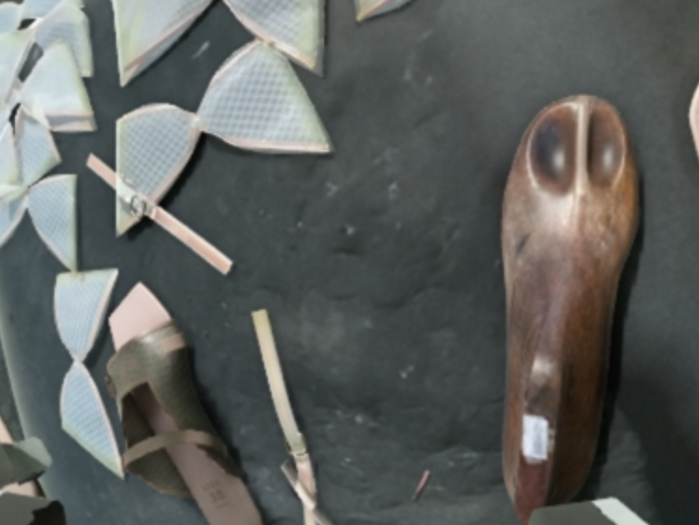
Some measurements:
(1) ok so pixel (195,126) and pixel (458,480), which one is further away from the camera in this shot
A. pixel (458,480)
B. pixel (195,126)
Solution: B
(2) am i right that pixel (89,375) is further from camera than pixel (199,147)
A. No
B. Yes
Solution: B
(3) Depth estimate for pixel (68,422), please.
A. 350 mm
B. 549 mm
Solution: B
